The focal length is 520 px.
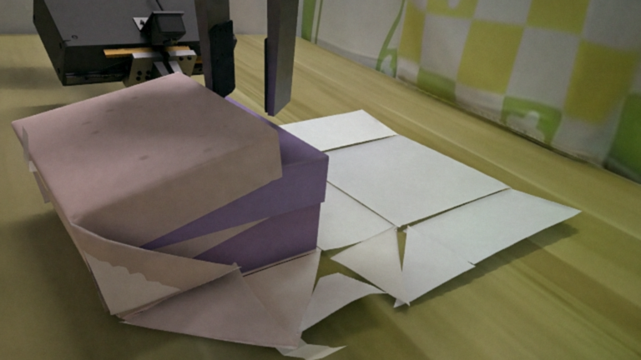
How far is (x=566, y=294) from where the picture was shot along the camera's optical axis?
11.70 inches

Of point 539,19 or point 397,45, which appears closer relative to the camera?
point 539,19

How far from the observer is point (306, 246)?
30.0cm

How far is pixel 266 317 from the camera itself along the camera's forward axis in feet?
0.795

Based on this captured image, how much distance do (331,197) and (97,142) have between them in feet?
0.554

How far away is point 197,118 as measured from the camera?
0.887ft

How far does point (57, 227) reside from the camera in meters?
0.309

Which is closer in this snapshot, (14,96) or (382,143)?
(382,143)

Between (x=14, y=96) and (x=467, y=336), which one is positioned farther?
(x=14, y=96)

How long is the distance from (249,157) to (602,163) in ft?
1.260

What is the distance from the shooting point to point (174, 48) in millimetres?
463

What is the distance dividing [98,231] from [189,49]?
29.2 cm

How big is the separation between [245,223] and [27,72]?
1.499 feet

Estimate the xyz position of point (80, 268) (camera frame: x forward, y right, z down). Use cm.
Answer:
(27.5, -12.6, 4.7)

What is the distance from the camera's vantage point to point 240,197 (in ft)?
0.835

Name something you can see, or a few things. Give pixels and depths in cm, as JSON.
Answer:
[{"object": "purple lid", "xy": [292, 188], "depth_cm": 27.3}, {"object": "purple gift box", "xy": [303, 227], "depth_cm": 29.2}]

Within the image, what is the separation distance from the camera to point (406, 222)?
1.149 ft

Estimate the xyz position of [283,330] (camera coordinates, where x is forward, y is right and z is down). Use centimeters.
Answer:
(23.8, -1.7, 6.9)
